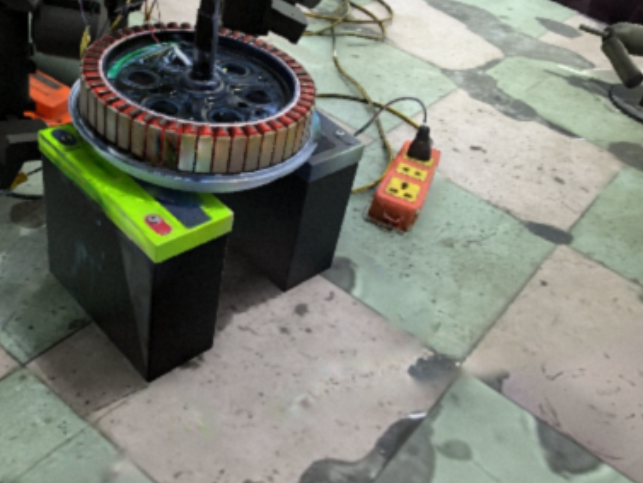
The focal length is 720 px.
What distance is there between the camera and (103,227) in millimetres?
607

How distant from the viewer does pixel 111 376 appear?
2.154ft

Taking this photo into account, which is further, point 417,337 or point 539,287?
point 539,287

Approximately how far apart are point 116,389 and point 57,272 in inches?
6.02

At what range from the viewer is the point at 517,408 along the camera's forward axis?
719 millimetres

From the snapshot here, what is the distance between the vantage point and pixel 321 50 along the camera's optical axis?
4.107 ft

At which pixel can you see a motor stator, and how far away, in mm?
(243, 89), 664 mm

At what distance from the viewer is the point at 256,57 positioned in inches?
27.88

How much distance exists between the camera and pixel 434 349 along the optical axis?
75.9 centimetres

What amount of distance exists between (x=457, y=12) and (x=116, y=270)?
44.68 inches

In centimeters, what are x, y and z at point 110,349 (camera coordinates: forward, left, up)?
(67.9, 20.0, -10.2)

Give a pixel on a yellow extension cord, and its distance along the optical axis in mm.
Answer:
[319, 33], 1282 mm

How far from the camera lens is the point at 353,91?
1.160 meters

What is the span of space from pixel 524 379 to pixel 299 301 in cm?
24.9

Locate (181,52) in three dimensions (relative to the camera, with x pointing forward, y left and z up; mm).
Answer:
(696, 136, 185)

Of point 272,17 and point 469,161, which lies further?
point 469,161

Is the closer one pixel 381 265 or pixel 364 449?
pixel 364 449

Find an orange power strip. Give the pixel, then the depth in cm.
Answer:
(401, 185), 91.4 cm

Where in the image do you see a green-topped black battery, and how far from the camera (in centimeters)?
(161, 243), 55.2 centimeters

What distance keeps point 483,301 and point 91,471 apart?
0.464 m

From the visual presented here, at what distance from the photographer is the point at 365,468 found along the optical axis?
63.4 centimetres
